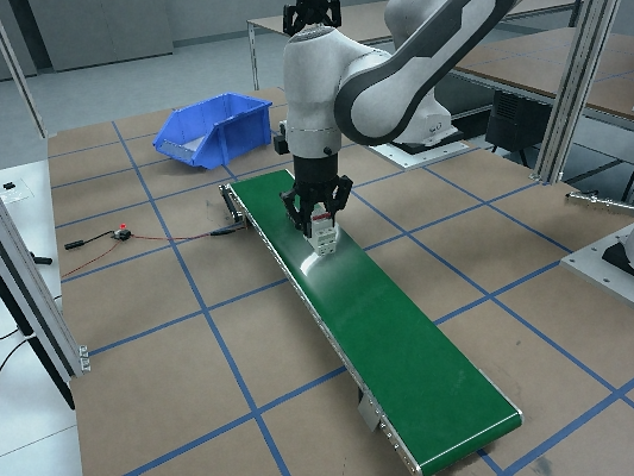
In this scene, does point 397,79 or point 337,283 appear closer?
point 397,79

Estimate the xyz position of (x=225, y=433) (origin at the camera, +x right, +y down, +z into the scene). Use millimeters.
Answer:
(-131, 279, 607)

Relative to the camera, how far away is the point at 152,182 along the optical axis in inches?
48.43

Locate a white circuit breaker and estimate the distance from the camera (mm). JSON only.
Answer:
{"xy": [324, 242], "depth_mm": 777}

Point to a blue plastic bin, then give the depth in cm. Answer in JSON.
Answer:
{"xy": [224, 143], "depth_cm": 126.6}

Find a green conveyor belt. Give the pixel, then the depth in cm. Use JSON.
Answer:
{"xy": [372, 318], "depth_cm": 68.6}

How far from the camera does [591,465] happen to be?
0.56 metres

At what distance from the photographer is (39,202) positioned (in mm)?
1316

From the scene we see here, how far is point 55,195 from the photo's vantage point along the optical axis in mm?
1186

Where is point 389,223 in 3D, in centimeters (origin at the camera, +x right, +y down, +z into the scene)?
(17.2, -3.5, 102.5)

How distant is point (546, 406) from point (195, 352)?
21.69 inches

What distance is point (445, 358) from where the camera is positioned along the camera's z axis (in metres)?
0.62

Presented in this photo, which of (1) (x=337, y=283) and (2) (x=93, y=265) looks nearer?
(1) (x=337, y=283)

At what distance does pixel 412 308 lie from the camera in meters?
0.70

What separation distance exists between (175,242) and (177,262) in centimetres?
7.9

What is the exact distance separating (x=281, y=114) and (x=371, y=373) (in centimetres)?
125.4

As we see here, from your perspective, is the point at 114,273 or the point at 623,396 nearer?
the point at 623,396

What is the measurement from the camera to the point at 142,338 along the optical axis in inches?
29.70

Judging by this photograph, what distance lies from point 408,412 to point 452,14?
48.3 cm

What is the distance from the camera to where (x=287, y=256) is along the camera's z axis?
0.82m
